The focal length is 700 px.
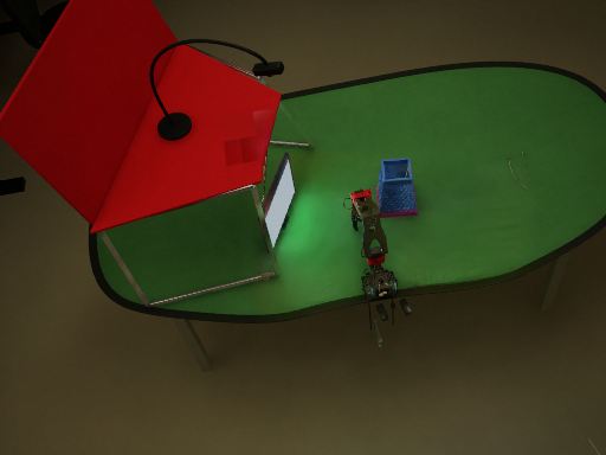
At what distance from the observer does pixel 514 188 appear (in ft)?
7.535

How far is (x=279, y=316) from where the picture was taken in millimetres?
2124

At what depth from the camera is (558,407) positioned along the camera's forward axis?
2617 millimetres

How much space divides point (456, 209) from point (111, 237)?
115.8 centimetres

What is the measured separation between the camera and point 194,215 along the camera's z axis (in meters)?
2.391

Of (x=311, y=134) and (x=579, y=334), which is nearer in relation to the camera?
(x=311, y=134)

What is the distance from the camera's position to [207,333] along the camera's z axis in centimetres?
296.5

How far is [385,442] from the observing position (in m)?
2.618

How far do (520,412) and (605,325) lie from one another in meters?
0.518

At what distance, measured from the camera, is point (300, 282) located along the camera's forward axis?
2.184 meters

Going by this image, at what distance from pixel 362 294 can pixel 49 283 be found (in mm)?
1728

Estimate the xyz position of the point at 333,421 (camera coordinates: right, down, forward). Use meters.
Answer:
(0.116, 0.744, 2.687)

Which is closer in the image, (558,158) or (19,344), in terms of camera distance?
(558,158)

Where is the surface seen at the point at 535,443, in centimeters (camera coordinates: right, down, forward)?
(84.9, 78.9, 255.1)

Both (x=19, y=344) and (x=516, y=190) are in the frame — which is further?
(x=19, y=344)

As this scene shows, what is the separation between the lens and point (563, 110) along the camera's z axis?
2.461m

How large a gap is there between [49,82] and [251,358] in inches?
59.87
